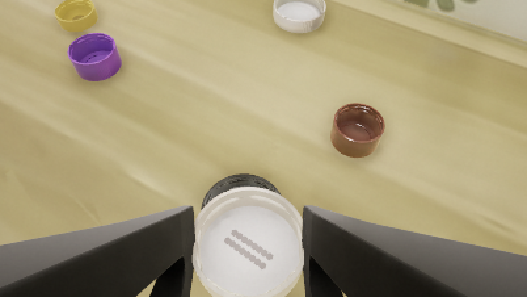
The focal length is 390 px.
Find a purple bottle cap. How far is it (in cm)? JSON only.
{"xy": [95, 58], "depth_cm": 28.2}
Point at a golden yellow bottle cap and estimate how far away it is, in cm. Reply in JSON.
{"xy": [78, 16], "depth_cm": 30.8}
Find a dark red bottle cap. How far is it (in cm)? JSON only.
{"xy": [354, 134], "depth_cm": 24.3}
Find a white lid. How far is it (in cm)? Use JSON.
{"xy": [292, 15], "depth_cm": 30.8}
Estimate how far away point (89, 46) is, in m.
0.280
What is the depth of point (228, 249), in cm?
10.9
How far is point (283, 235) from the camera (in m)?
0.111
